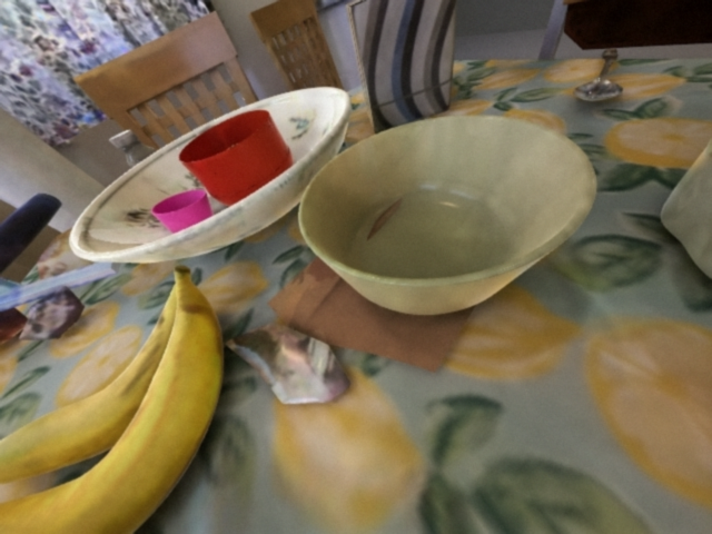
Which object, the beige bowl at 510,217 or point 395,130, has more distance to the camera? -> point 395,130
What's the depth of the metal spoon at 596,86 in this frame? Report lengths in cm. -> approx. 24 cm
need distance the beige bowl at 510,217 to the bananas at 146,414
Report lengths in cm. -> approx. 24 cm
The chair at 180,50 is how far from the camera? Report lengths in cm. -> approx. 58 cm
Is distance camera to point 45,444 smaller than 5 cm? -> no
